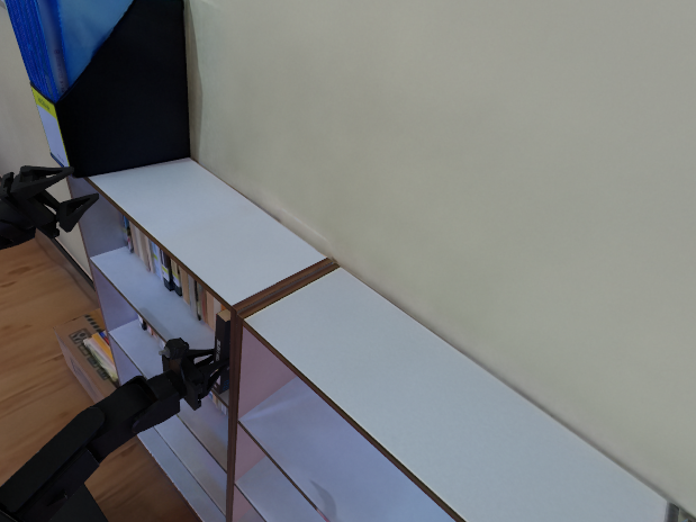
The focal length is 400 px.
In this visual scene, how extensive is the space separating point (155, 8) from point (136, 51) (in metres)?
0.084

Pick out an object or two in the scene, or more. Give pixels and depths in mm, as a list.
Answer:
- blue folders (68, 5): 662 mm
- black magazine file holder (128, 88): 805 mm

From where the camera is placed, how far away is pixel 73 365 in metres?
1.626

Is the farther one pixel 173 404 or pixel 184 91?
pixel 184 91

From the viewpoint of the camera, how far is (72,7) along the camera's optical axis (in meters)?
0.668

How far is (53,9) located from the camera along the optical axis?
2.152 feet

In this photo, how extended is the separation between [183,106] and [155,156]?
131 mm

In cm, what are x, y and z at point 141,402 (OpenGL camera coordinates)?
(-33.5, -22.8, -62.8)

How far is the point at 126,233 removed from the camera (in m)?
1.074

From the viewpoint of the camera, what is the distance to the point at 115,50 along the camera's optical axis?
75.1cm

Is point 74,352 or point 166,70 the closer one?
point 166,70

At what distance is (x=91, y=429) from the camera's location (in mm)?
574

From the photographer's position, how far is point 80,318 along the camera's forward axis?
167.3 centimetres

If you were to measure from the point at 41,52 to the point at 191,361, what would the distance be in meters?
0.586

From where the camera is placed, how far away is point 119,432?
60.6 centimetres

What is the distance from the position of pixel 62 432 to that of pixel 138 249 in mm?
603

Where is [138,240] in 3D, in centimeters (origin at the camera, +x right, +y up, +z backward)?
(-55.5, 5.1, -105.4)

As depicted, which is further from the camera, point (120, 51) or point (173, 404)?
point (120, 51)
